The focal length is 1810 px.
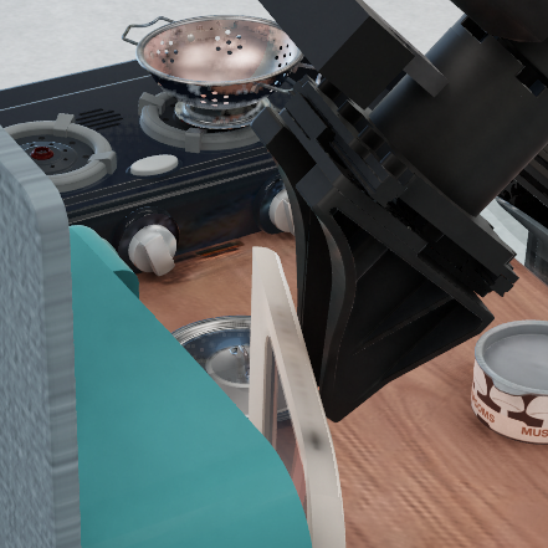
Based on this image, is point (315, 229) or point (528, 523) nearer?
point (315, 229)

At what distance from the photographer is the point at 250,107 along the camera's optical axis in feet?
3.523

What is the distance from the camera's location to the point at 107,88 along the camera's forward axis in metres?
1.129

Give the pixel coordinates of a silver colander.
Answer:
(209,100)

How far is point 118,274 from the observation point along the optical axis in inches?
29.25

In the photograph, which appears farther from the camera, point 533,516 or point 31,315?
point 533,516

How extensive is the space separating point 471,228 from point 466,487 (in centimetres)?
23.2

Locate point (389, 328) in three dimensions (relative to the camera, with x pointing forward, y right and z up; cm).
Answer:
(70.3, 4.5, -2.1)

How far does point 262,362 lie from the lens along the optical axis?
2.471 feet

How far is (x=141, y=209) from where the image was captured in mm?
1014

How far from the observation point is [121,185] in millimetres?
1024

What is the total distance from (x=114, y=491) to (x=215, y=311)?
1.242ft

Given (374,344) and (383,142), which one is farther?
(374,344)

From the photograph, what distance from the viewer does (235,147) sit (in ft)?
3.492

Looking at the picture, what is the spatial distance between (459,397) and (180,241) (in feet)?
0.661

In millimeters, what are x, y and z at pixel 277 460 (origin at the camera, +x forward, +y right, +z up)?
(643, 1, -66)

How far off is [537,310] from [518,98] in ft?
1.184

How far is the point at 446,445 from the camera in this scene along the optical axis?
89.7 cm

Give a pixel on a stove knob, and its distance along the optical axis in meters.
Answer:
[159,245], 1.008 meters
